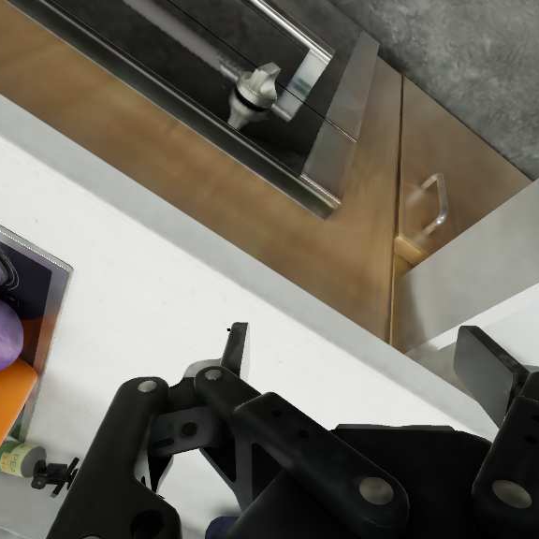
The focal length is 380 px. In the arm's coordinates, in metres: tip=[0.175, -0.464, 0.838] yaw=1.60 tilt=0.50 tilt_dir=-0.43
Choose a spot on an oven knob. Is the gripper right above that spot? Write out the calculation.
Oven knob: pixel (261, 91)
Where the gripper would land: (395, 7)
Offset right in the image ~ -0.102 m
Offset up in the image ~ 0.029 m (measured in the arm's xy plane; from this camera angle, the point appears below the landing spot)
Image right, in the arm's axes = (cos(yaw), sin(yaw)) = (cos(1.60), sin(1.60)) = (-0.029, 1.000)
Image up, in the arm's axes = (-sin(yaw), cos(yaw)) = (-1.000, -0.029)
Move = offset right * image right + offset up * image up = -0.102 * (-0.029, 1.000) + 0.029 * (-1.000, -0.029) = (-0.026, -0.103) m
Target = tip + move = (0.175, -0.464) + (-0.026, -0.103) = (0.149, -0.567) m
Distance to move = sqrt((-0.026)**2 + (-0.103)**2) = 0.106 m
Lined up (within 0.02 m)? 0.106 >= 0.02, so no
